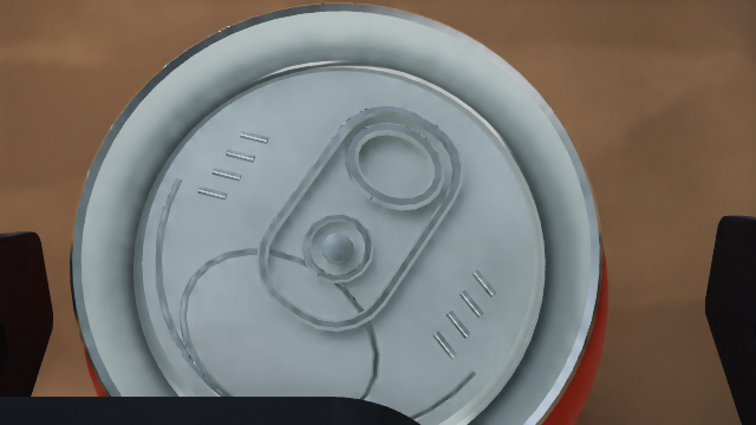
[request] Camera frame question: should the TCP go up or down to point at the surface at (692, 332)?
[reply] down
[request] The surface at (595, 97): nearer than 9 cm to the end effector's fingertips? Answer yes or no.
[reply] No.
[request] The surface at (692, 332): left or right of the hand?
[reply] right
[request] In this picture, the surface at (675, 401) is left of the gripper or right?
[reply] right
[request] In the robot's wrist image, does the tool tip move up or down to aim at the surface at (675, 401)?
[reply] down
[request] how far forward along the gripper's axis is the surface at (692, 332) relative to the finger tips
Measure in centimetres. Just the number.
[reply] 7.5
[request] tcp to the surface at (675, 401) along the approach axis, how far
Measure in centimetres. Just the number.
[reply] 6.5
